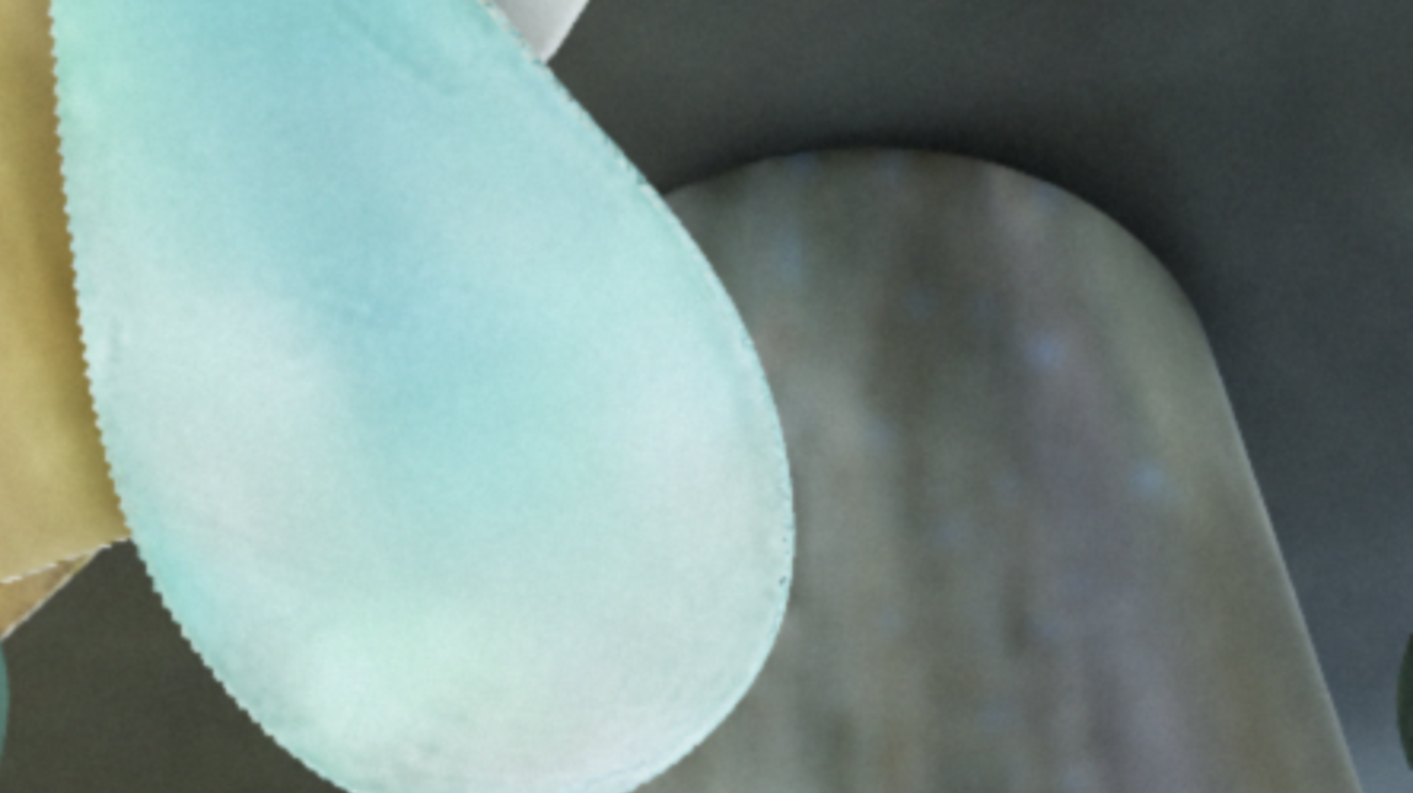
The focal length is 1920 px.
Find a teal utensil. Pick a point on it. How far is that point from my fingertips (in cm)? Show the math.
Where the fingertips would meet: pixel (692, 464), depth ≈ 11.4 cm
Teal utensil: pixel (459, 574), depth ≈ 16.6 cm
Ahead = object depth - fingertip depth = 16.6 - 11.4 = 5.2 cm
Right of the fingertips ≈ -1.8 cm
Down from the fingertips ≈ 1.7 cm
Straight-line distance = sqrt(ahead^2 + right^2 + down^2) = sqrt(5.2^2 + (-1.8)^2 + 1.7^2) = 5.8 cm
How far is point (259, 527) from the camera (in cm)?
16.6
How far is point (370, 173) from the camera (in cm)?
15.5
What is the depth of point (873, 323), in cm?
27.1
